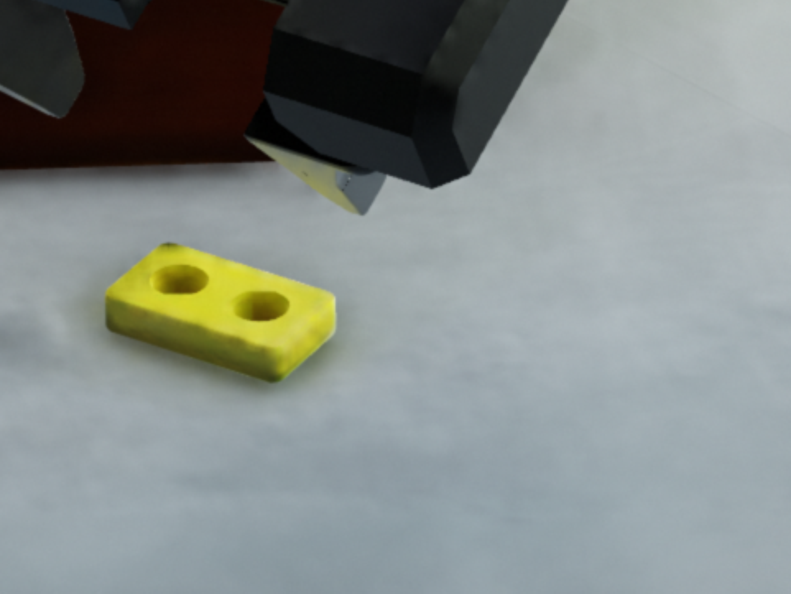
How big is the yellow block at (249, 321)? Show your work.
True size ≈ 4.7 cm
Endpoints: (116, 280), (322, 344)
Apparent size = √((322 − 116)² + (344 − 280)²) = 216 px
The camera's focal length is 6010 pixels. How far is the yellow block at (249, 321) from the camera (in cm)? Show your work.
Distance = focal length × true size ÷ apparent size = 6010 × 4.7 ÷ 216 = 130.8 cm
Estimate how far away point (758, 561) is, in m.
1.220
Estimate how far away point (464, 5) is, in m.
1.153
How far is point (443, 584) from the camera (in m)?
1.215
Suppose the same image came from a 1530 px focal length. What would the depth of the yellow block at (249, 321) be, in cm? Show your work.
Distance = focal length × true size ÷ apparent size = 1530 × 4.7 ÷ 216 = 33.3 cm
